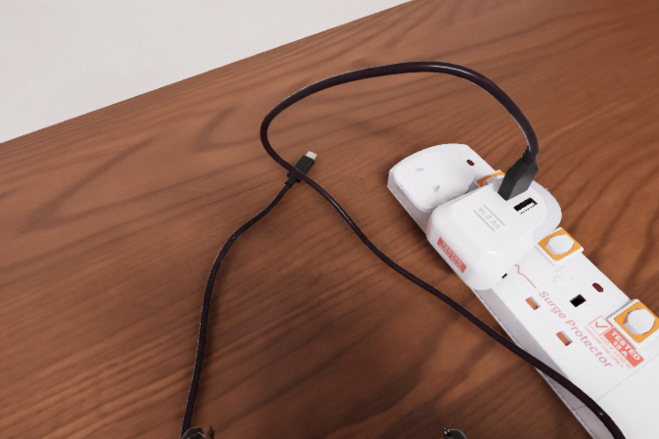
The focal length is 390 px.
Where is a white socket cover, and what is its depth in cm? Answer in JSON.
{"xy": [440, 176], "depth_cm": 26.3}
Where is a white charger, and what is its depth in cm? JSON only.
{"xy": [476, 234], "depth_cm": 20.5}
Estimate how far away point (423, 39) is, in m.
0.397
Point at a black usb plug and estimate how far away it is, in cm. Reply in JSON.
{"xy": [527, 170], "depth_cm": 19.6}
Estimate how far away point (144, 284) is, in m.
0.263
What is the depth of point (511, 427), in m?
0.207
